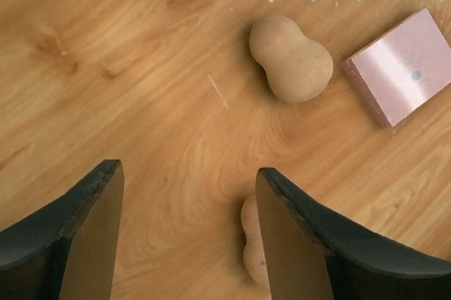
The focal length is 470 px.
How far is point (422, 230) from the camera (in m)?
0.310
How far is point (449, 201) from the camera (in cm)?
31.8
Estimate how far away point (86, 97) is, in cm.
26.0
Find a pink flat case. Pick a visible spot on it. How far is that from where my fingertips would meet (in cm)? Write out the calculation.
Where the fingertips would meet: at (188, 159), depth: about 14.7 cm
Pink flat case: at (402, 67), depth: about 30.5 cm
Ahead = object depth - fingertip depth = 30.5 - 14.7 = 15.8 cm
Right of the fingertips: about 14.3 cm
Down from the fingertips: about -5.7 cm
Straight-line distance = sqrt(ahead^2 + right^2 + down^2) = sqrt(15.8^2 + 14.3^2 + (-5.7)^2) = 22.1 cm
